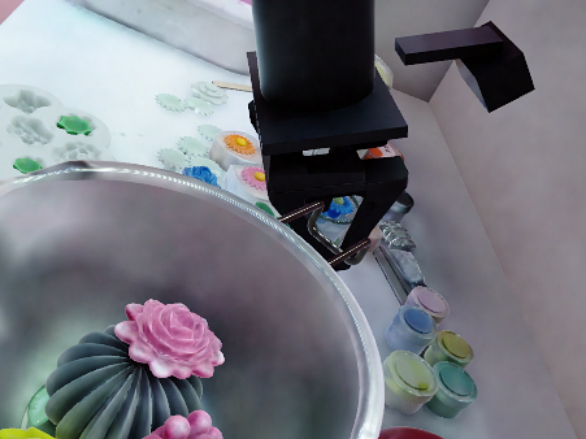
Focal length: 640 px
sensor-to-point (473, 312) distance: 506 millimetres
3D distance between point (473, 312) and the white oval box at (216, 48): 365 millimetres
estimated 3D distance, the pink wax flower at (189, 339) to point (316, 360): 48 millimetres
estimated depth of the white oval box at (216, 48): 655 millimetres
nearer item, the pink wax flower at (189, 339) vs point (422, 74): the pink wax flower at (189, 339)
